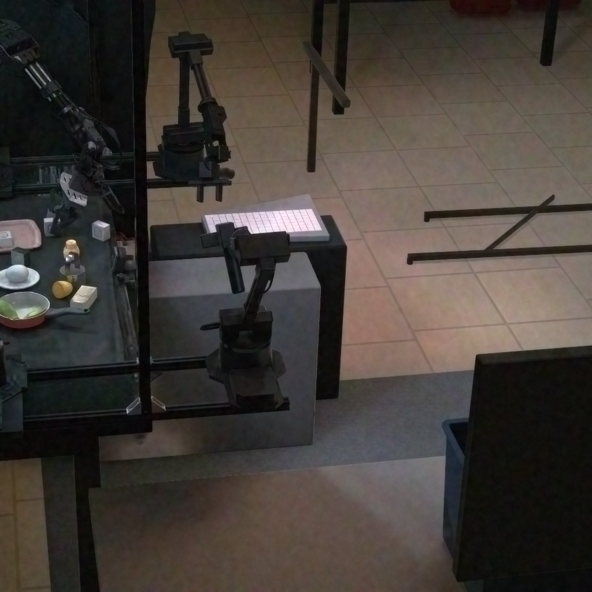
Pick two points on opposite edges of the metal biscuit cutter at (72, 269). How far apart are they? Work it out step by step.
Actual size: about 5.5 cm
Endpoints: (59, 270), (84, 269)
Size in the image = sqrt((84 - 59)^2 + (270 - 269)^2) = 25 px
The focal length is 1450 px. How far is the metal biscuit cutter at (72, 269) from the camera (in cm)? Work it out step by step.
Depth = focal length * actual size / size in the image = 1450 * 5.5 / 25 = 319.0 cm
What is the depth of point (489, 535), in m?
2.086
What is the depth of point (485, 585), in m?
2.278
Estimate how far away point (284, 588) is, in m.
2.385
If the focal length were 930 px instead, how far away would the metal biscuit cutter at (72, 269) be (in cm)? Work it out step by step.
Depth = focal length * actual size / size in the image = 930 * 5.5 / 25 = 204.6 cm
